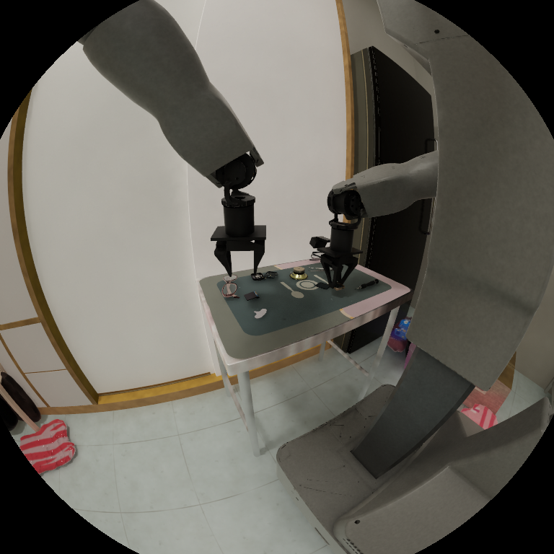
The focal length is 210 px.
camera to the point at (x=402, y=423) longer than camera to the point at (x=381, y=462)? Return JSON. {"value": false}
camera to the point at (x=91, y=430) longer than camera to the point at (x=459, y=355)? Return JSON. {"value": true}
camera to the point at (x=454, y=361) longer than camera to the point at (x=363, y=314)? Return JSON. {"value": false}
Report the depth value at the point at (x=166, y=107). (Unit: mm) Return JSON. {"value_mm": 168}
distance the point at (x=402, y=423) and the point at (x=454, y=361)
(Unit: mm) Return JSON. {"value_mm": 192}
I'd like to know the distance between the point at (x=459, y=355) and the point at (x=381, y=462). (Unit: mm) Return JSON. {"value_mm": 375}
